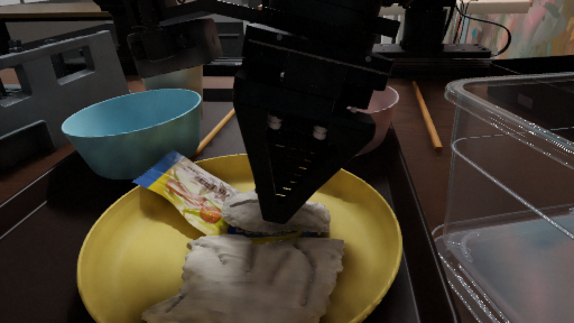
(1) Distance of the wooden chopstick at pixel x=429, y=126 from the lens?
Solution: Roughly 40.3cm.
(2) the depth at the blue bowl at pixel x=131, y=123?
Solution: I'd estimate 38.3cm.
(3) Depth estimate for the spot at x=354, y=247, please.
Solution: That's 23.2cm.
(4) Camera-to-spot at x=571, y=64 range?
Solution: Maybe 52.2cm.
